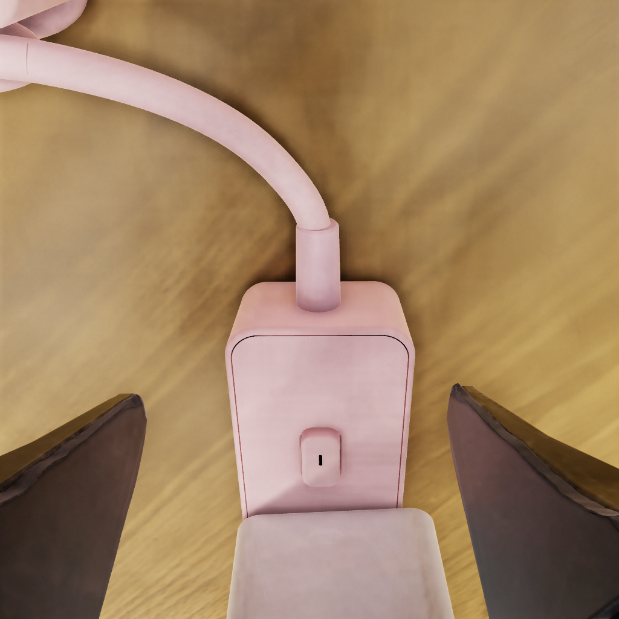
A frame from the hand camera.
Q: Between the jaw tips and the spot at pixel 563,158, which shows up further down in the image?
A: The jaw tips
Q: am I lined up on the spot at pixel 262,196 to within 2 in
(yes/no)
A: Yes
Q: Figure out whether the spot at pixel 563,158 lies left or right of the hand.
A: Right
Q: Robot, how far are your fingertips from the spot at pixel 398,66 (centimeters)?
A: 7.6 cm
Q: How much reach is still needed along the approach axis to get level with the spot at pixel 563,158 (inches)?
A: 1.5 in
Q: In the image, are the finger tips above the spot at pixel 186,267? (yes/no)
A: No
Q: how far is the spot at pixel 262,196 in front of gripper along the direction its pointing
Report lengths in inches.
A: 1.5 in
